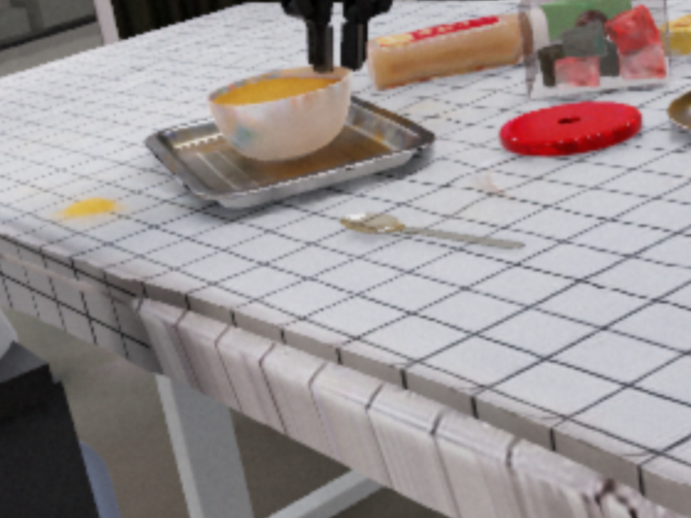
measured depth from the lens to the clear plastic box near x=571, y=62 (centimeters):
100.9
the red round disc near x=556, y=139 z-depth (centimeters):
87.2
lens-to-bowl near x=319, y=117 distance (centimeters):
94.5
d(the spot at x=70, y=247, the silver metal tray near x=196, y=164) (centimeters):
18.0
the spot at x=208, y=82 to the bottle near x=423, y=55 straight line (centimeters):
30.0
